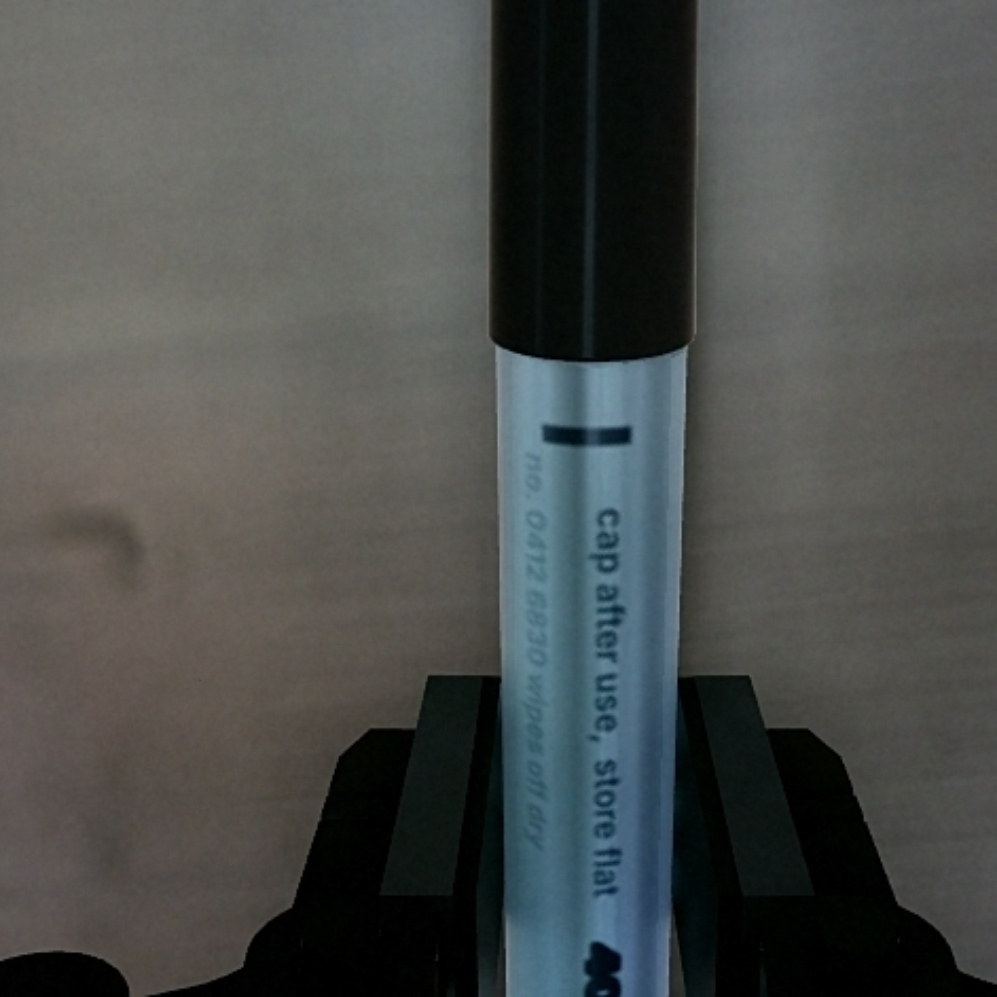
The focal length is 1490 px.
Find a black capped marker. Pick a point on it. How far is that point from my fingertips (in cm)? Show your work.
Where the fingertips would meet: pixel (588, 805), depth: about 13.3 cm
Black capped marker: pixel (595, 420), depth: about 11.4 cm
Forward = object depth - fingertip depth = 11.4 - 13.3 = -1.9 cm
Right of the fingertips: about 0.0 cm
Down from the fingertips: about -3.4 cm
Distance = sqrt(forward^2 + right^2 + down^2) = sqrt((-1.9)^2 + 0.0^2 + (-3.4)^2) = 3.9 cm
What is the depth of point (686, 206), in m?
0.112
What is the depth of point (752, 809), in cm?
11.2
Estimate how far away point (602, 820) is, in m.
0.126
